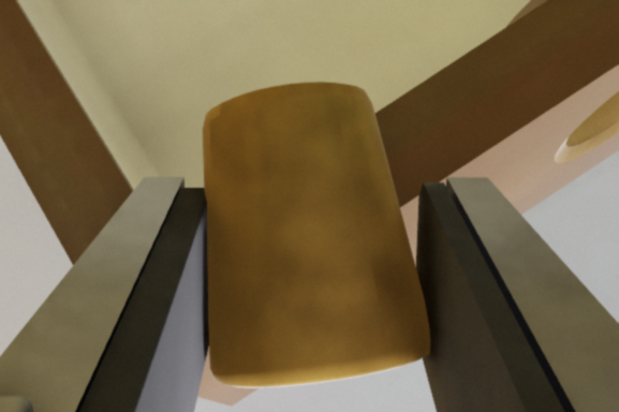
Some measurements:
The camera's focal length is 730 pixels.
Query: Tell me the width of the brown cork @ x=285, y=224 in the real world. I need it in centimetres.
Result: Approximately 1.9 centimetres
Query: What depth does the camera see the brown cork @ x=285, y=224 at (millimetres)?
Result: Approximately 63 millimetres
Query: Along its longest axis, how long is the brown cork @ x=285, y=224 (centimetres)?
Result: Approximately 2.6 centimetres
